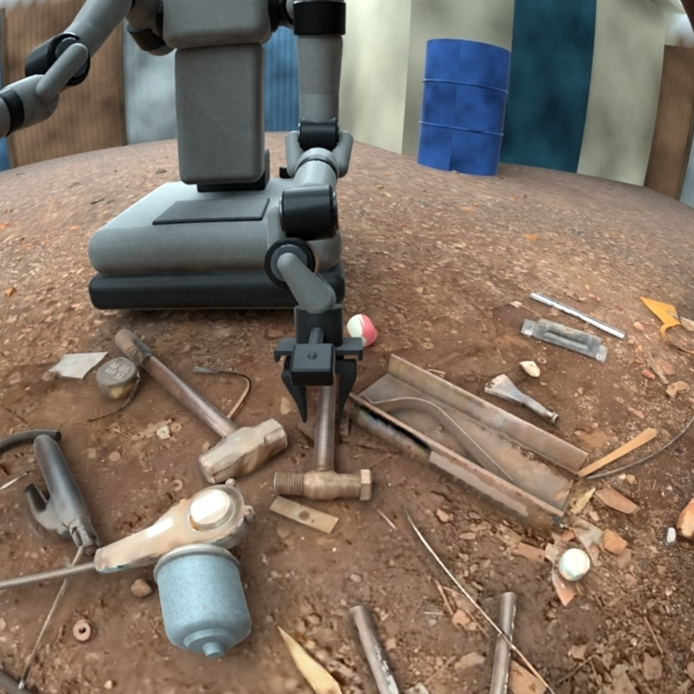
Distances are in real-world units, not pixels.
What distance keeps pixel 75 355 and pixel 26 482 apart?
28.6 centimetres

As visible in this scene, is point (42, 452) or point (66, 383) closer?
point (42, 452)

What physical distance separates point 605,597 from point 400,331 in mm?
555

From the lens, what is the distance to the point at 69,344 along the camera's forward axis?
660 mm

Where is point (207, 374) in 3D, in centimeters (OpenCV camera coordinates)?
(-21.8, 4.4, 61.9)

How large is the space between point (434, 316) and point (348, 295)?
0.186 m

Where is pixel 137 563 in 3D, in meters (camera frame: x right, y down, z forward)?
(-0.190, 0.201, 0.309)

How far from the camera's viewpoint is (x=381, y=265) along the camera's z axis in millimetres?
1014

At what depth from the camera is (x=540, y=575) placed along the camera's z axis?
0.362 metres

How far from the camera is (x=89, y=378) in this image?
585 mm

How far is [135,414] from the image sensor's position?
0.531 metres

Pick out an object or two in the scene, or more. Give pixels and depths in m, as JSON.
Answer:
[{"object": "bolt head hammer", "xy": [308, 482], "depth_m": 0.429}, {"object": "long thin rod", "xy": [552, 693], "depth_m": 0.235}, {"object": "small flat rectangular plate", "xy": [325, 522], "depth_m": 0.416}, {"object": "rusty steel channel", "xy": [543, 494], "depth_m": 0.447}, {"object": "yellowish pointed scrap", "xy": [321, 676], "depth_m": 0.276}]

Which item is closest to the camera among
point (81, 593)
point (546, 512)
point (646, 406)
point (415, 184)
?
point (81, 593)

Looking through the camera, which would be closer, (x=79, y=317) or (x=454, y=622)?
(x=454, y=622)

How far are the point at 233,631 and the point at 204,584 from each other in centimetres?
4.5

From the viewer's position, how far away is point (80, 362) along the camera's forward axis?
61.1 centimetres

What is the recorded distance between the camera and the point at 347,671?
28.4 cm

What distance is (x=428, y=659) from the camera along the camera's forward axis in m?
0.294
